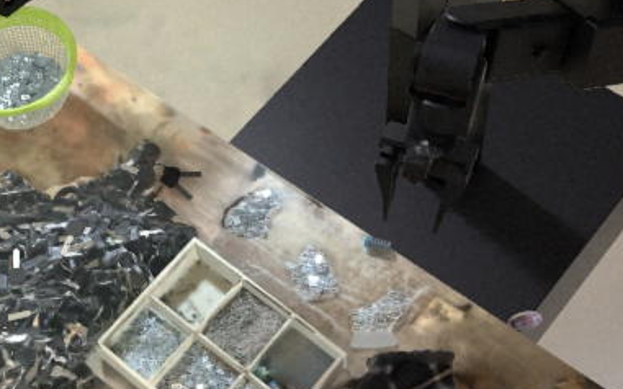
Depth of point (553,13) from the viewer?
Options: 290cm | 40cm | 78cm | 150cm
150cm
Estimate, in the real 3D scene, the distance from point (31,245) to point (442,234).
Options: 215cm | 140cm | 92cm | 60cm
92cm
Has point (555,84) got more than 100cm of space between it and the camera?
Options: No | Yes
Yes
How much farther from the viewer is point (401,111) than point (164,178)?
Options: 60cm | 42cm
60cm
